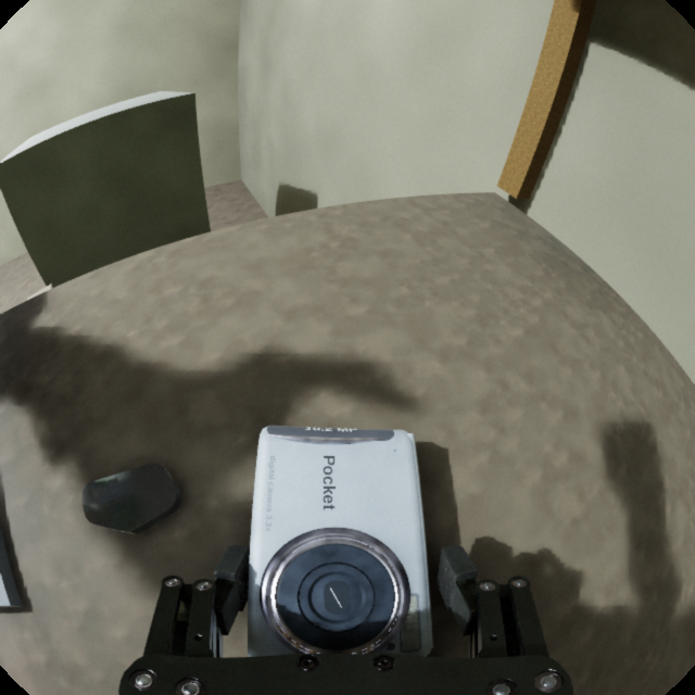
Estimate the camera's range to the point at <488, 154>.
A) 4.4 in
B) 8.7 in
C) 17.4 in
C

Compare the depth of the point at <451, 79> and the point at <316, 134>. Which is farther?
A) the point at <316, 134>
B) the point at <451, 79>
A

How far back from the lens is the point at <253, 2>?
A) 207.6 in
B) 34.9 in
C) 114.6 in
D) 63.3 in
B

Need depth of the point at <261, 630> from the camera.
A) 11.5 in
B) 2.9 in
C) 5.8 in
B

Depth estimate for the point at <539, 71>, please.
A) 16.4 in
B) 10.4 in
B

Depth reading at the point at <457, 123>?
A) 8.8 in
B) 18.2 in
B

